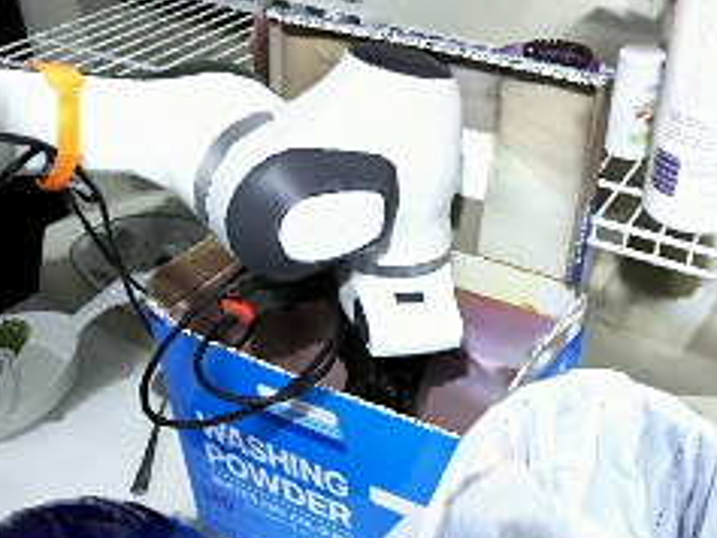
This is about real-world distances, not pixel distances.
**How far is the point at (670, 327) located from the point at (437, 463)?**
0.570 m

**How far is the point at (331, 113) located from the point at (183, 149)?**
0.099 m

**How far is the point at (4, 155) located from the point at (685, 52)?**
0.431 m

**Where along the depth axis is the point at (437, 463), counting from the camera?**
0.590 m

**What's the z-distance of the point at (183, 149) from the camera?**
0.562 m

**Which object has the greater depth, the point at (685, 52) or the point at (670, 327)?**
The point at (670, 327)

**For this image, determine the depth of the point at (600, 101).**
0.562 m

